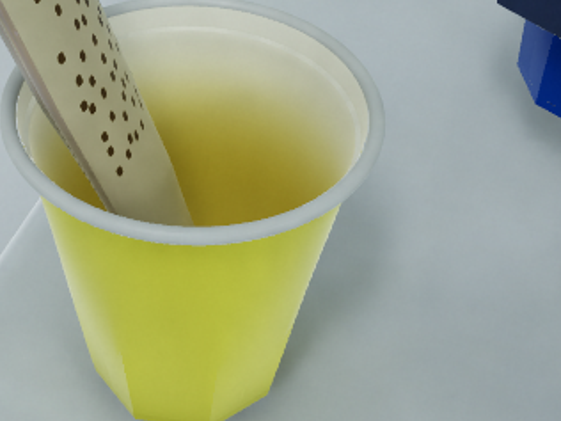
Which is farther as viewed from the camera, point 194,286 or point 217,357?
point 217,357

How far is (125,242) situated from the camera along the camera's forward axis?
198mm

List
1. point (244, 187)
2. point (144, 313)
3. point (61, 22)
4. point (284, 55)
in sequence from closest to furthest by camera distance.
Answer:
1. point (61, 22)
2. point (144, 313)
3. point (284, 55)
4. point (244, 187)

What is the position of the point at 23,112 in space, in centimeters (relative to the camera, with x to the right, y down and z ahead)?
(-5.1, -1.9, 21.6)

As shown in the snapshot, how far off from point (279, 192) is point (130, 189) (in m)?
0.050

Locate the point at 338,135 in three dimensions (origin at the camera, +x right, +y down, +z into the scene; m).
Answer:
(0.012, -0.016, 0.233)

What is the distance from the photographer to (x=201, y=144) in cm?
26.0

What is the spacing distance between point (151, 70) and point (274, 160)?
35 millimetres

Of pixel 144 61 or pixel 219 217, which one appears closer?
pixel 144 61

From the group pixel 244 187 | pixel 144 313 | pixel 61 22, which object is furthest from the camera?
pixel 244 187

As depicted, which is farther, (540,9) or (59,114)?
(540,9)

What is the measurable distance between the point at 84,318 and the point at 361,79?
3.15 inches

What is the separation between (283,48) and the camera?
0.240m

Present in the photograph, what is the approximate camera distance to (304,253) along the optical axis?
0.215m

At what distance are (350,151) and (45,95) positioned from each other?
0.210ft

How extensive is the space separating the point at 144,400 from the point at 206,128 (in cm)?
6.4

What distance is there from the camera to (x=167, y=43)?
244mm

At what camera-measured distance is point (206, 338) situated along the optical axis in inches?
8.75

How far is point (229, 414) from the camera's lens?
257mm

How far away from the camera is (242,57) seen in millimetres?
246

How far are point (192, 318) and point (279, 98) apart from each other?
0.058 m

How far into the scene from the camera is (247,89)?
0.250m

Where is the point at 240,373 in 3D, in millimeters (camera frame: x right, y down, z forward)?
(-9, 36, 241)
